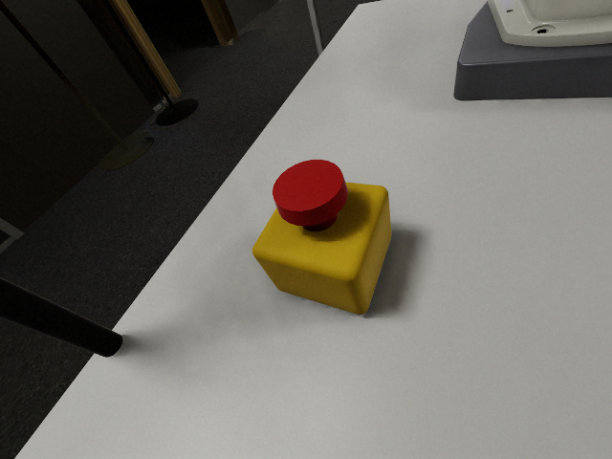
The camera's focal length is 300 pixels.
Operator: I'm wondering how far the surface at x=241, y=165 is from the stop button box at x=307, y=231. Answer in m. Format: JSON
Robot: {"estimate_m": 0.191}
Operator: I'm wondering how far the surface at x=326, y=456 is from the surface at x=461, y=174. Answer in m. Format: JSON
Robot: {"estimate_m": 0.221}
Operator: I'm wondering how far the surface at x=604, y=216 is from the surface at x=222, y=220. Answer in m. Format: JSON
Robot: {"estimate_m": 0.291}
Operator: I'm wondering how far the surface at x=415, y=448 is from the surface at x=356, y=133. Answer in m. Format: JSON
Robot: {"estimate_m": 0.272}
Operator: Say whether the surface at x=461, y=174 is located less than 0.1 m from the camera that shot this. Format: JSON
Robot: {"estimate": false}
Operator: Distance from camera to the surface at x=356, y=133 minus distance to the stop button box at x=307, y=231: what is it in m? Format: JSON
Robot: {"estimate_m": 0.141}
